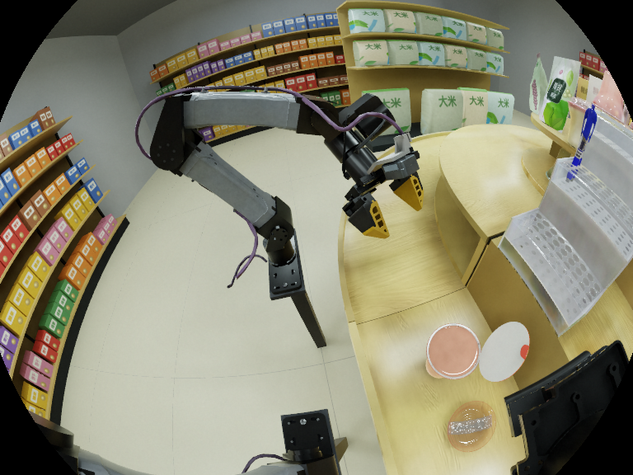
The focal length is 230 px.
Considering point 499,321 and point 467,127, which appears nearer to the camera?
point 499,321

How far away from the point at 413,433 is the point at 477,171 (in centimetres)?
56.1

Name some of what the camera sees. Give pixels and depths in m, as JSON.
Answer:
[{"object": "white green snack pouch", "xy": [546, 115], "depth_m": 0.304}, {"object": "pink jelly cup", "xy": [464, 354], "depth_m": 0.257}]

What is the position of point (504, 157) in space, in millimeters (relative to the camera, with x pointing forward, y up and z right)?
(493, 234, 547)

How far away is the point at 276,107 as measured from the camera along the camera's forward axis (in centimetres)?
30.7

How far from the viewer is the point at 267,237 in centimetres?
46.9

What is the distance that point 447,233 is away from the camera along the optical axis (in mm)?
510

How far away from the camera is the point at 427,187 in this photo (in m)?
0.680

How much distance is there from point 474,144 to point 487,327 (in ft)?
1.754

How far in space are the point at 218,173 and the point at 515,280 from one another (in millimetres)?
522

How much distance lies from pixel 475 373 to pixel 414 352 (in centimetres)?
12.7

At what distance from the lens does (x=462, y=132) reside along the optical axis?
63.8 cm

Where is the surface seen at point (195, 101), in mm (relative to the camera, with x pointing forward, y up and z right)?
(270, 201, -179)

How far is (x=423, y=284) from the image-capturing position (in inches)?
17.53

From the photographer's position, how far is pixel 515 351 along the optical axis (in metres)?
0.186

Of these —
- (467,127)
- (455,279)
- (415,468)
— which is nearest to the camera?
(415,468)

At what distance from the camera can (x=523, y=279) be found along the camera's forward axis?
245 mm

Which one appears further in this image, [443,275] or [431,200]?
[431,200]
